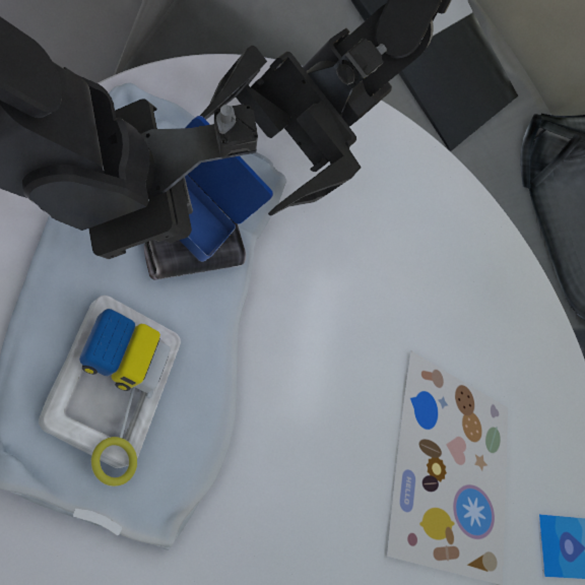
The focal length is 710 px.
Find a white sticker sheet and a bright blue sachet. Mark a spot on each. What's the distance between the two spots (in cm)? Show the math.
White sticker sheet: at (458, 448), depth ≈ 74.3 cm
Bright blue sachet: at (581, 537), depth ≈ 79.6 cm
Difference across the image ≈ 19.0 cm
Depth difference = 79.6 − 74.3 = 5.3 cm
Distance = √(difference across the image² + depth difference²) = √(19.0² + 5.3²) = 19.7 cm
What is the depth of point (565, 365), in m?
0.886
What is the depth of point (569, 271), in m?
1.322
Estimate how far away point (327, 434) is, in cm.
66.4
